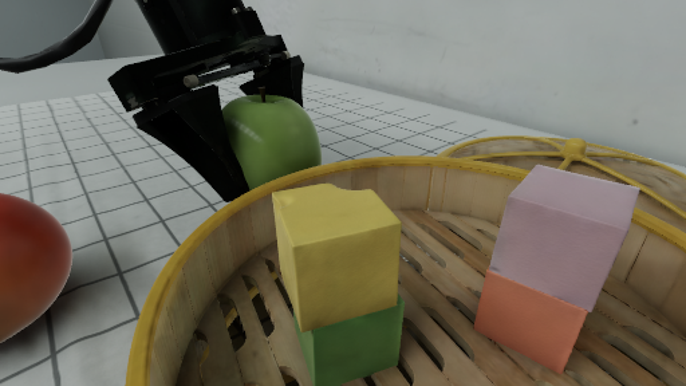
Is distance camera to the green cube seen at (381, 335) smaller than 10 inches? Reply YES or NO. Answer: YES
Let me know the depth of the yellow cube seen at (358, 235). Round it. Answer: 4 inches
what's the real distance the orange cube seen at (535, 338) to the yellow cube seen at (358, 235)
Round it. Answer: 3 inches
